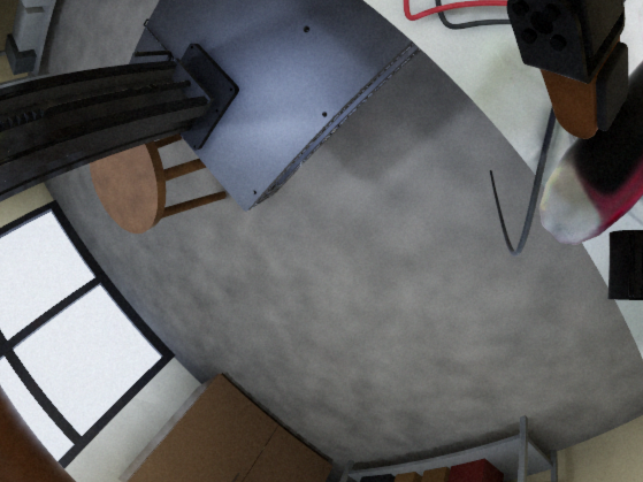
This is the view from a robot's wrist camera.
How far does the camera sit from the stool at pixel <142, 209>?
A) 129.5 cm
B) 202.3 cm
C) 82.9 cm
C)

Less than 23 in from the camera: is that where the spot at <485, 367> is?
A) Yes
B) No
B)

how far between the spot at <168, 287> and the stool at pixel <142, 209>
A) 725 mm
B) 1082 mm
B)

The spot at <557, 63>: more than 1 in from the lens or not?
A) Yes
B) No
A)

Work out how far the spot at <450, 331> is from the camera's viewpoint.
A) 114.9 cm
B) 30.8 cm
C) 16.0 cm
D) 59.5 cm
A)

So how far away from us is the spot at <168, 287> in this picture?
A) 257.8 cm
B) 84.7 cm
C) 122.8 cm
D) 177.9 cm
D)

